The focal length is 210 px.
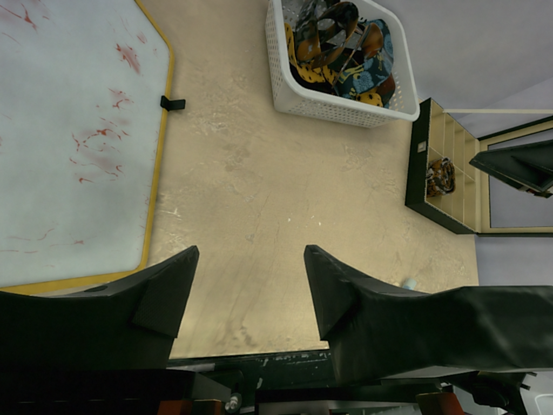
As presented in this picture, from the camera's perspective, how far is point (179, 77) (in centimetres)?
34.6

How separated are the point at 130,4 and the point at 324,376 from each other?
0.633 meters

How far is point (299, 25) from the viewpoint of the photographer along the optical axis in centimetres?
36.1

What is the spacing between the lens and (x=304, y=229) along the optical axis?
40.6 cm

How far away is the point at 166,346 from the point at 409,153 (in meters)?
0.698

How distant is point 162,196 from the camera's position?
0.308 metres

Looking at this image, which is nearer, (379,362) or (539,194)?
(379,362)

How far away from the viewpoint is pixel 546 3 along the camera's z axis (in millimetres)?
442

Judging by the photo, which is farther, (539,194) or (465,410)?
(465,410)

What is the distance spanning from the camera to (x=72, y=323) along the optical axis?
53 millimetres

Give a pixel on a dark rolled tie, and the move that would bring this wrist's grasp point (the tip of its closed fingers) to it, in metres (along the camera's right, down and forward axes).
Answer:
(443, 181), offset (0.419, -0.086, 0.358)

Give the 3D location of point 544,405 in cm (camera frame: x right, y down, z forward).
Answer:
(44.2, 32.7, 34.2)

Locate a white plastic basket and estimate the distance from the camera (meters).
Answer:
(288, 98), 0.363 meters

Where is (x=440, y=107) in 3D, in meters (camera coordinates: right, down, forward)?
(0.490, -0.298, 0.619)

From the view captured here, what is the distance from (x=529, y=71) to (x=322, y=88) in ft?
2.076

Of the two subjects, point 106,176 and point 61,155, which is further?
point 106,176

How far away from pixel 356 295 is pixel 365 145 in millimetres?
521

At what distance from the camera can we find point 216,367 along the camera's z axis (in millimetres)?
302

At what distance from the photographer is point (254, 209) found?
1.206 ft
